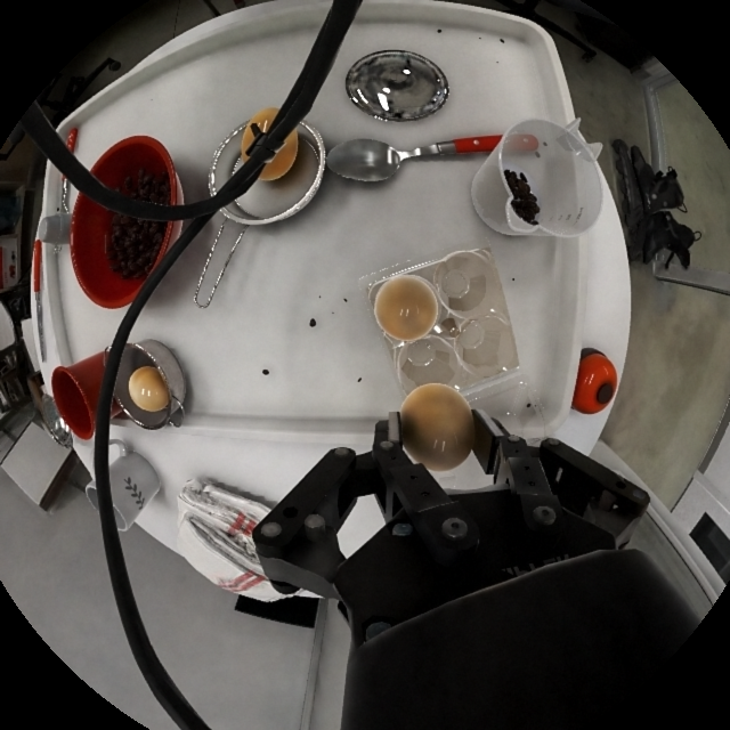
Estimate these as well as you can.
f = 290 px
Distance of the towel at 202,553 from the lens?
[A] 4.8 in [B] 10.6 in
[B]
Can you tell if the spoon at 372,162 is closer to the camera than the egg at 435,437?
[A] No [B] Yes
[A]
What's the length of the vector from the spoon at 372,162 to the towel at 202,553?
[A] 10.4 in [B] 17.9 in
[B]
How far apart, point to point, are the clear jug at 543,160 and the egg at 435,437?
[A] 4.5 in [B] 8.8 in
[B]
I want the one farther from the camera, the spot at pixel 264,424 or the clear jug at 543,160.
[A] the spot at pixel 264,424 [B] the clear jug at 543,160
[A]
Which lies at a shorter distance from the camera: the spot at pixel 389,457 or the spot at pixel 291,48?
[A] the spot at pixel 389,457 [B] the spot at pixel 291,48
[A]
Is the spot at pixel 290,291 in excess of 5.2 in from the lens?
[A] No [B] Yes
[B]
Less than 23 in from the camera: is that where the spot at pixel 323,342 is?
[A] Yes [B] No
[A]
